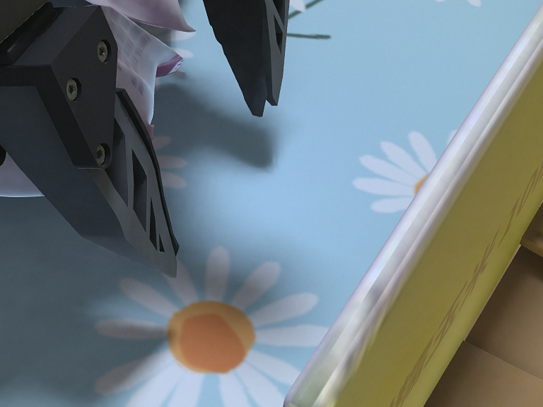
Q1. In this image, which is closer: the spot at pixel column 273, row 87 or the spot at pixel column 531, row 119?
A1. spot at pixel column 531, row 119

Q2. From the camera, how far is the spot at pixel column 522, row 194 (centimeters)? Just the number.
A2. 34.0

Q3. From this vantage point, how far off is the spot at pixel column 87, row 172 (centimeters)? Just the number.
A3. 30.8

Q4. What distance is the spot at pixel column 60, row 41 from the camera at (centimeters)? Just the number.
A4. 28.9

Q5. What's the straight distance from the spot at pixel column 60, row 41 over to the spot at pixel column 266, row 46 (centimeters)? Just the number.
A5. 11.9

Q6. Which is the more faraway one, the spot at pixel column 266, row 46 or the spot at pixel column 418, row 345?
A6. spot at pixel column 266, row 46

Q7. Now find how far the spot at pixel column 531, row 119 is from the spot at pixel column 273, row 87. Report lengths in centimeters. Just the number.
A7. 12.5

